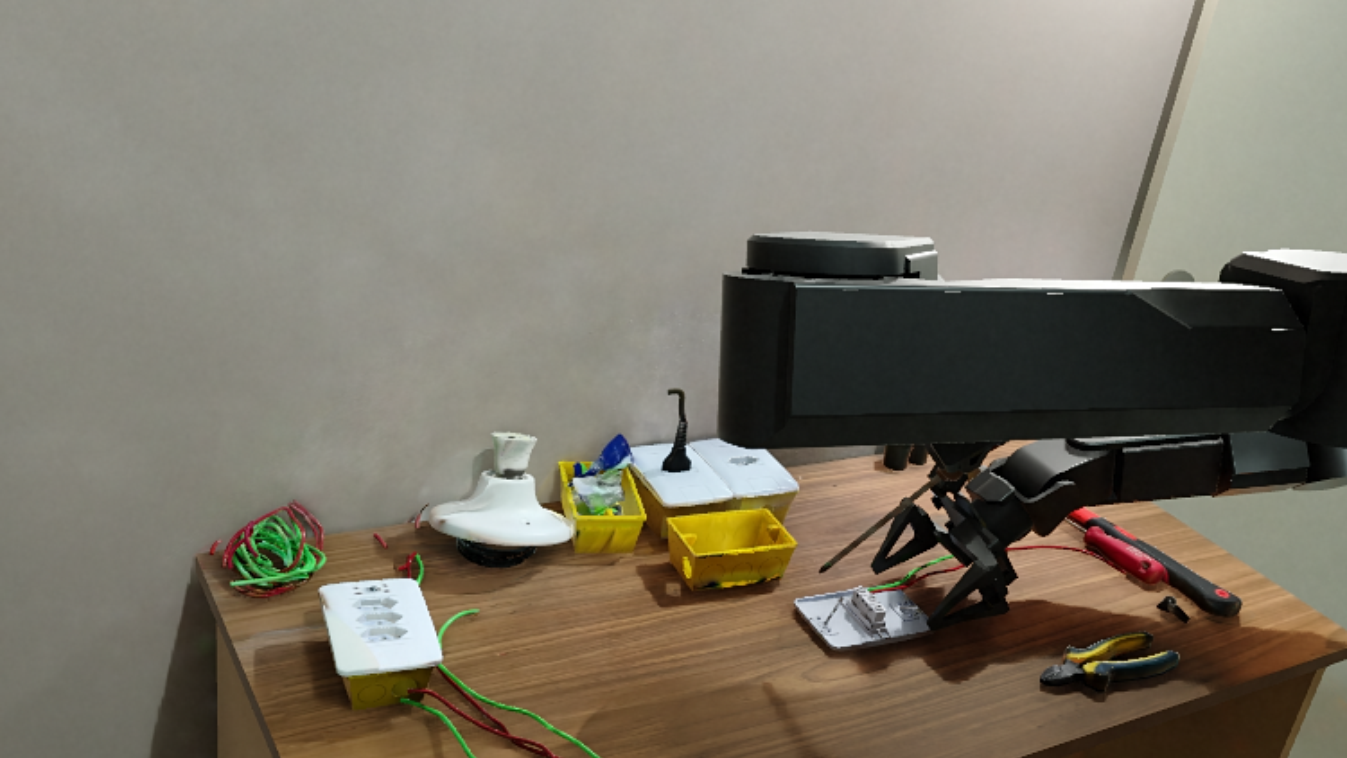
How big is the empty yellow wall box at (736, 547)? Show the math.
Real size ≈ 12.4 cm
Edges: (670, 555), (795, 541)
Size in pixels = sqrt((795 - 670)^2 + (555 - 541)^2) = 126 px
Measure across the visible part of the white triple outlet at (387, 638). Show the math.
Real size ≈ 8.1 cm
Edges: (332, 652), (434, 628)
Size in pixels = sqrt((434 - 332)^2 + (652 - 628)^2) = 105 px
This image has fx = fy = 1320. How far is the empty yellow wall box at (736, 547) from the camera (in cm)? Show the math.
Distance from the camera = focal length * real size / size in pixels = 1320 * 12.4 / 126 = 129.9 cm
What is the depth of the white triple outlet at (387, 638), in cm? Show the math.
Distance from the camera = focal length * real size / size in pixels = 1320 * 8.1 / 105 = 101.8 cm
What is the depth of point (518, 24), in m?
1.131
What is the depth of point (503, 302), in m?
1.246
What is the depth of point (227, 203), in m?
1.067
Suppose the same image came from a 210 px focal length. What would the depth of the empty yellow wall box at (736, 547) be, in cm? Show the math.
Distance from the camera = focal length * real size / size in pixels = 210 * 12.4 / 126 = 20.7 cm
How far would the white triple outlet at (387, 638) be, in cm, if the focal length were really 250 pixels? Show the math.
Distance from the camera = focal length * real size / size in pixels = 250 * 8.1 / 105 = 19.3 cm
